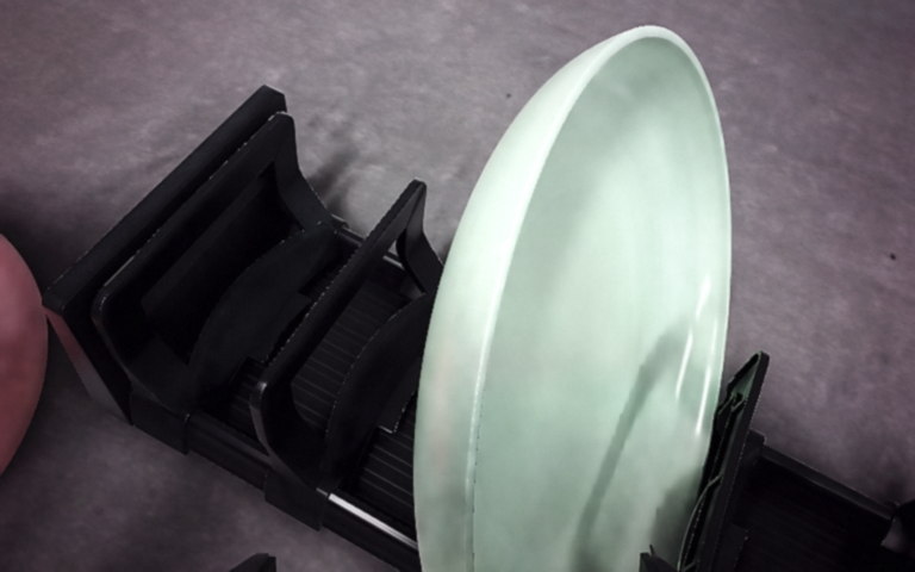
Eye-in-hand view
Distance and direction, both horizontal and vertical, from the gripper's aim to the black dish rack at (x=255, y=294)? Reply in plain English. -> To center the black dish rack at (x=255, y=294) on the tool axis, the gripper moves 0.082 meters to the left and 0.003 meters up.
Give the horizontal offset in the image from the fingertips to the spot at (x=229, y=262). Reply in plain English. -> The left/right gap between the gripper fingers and the spot at (x=229, y=262) measures 0.093 meters to the left.
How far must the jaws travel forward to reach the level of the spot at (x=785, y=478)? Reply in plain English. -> Along where the gripper points, the separation between its tips and the spot at (x=785, y=478) is 0.177 meters.
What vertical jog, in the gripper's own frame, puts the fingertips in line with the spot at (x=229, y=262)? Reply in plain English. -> In the gripper frame, the vertical correction needed to align with the spot at (x=229, y=262) is 0.015 meters up.
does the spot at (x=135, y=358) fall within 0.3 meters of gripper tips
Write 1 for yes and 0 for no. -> 1
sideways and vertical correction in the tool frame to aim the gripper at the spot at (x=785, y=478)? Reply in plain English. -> To line the gripper up with the spot at (x=785, y=478) in its own frame, it should move 0.132 meters to the right and 0.070 meters down.
